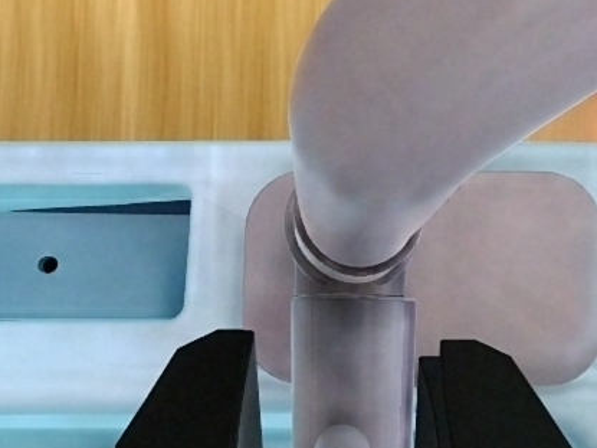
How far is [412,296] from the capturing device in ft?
0.630

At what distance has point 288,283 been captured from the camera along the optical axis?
19.3 cm

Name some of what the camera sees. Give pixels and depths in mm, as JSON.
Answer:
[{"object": "gray faucet handle", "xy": [360, 383], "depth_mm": 148}]

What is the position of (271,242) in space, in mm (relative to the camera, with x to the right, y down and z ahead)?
(-7, 5, 195)

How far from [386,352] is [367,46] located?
99 mm

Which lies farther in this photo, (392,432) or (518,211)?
(518,211)

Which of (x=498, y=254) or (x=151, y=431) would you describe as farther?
(x=498, y=254)

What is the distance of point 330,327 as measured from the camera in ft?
0.494

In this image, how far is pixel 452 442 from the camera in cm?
10.0

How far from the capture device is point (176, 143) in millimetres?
211

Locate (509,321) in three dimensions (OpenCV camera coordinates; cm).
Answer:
(5.1, 2.4, 19.1)

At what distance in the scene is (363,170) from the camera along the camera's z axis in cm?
6.7

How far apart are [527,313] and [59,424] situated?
0.134m

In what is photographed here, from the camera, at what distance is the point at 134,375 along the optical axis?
201 mm

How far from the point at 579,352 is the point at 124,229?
13.5 centimetres

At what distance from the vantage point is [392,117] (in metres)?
0.060

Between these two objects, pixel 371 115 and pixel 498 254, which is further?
pixel 498 254

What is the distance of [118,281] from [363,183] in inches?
7.29
